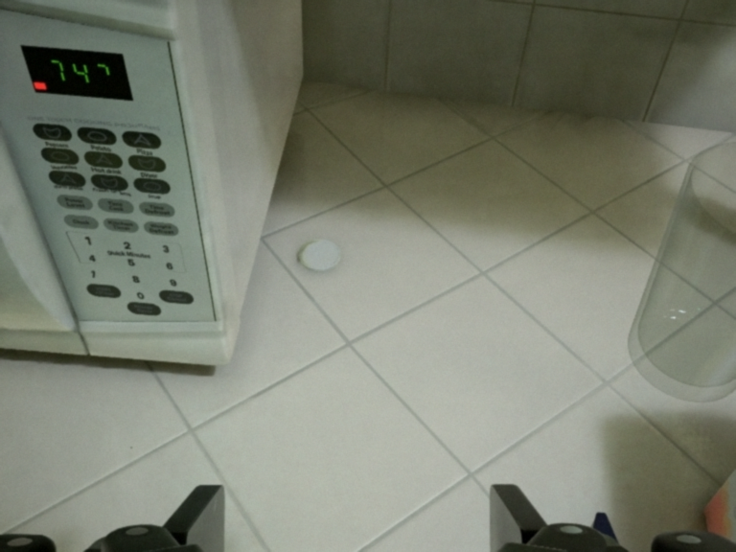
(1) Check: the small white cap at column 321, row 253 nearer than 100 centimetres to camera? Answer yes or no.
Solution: Yes
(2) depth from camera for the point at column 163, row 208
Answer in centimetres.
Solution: 33.2
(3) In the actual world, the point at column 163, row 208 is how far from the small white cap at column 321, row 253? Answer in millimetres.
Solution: 187
